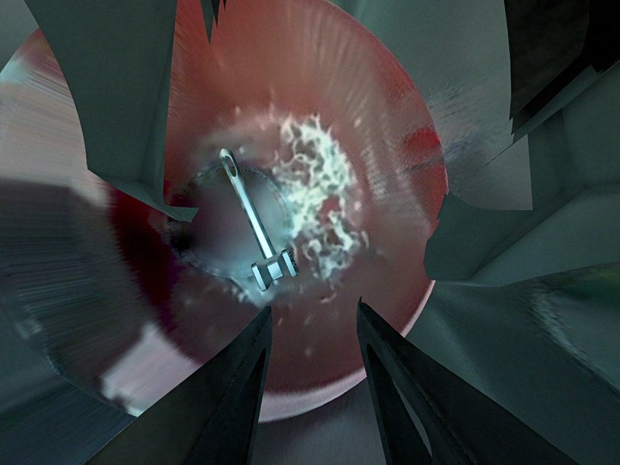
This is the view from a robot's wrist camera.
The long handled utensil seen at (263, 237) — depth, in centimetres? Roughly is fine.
30 cm
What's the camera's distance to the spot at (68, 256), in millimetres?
203 mm
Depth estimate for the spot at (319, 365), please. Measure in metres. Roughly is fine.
0.23 m
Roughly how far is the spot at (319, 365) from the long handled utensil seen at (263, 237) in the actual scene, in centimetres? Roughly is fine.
19 cm
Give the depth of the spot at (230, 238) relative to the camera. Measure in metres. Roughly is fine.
0.32 m
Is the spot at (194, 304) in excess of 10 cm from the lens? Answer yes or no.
yes
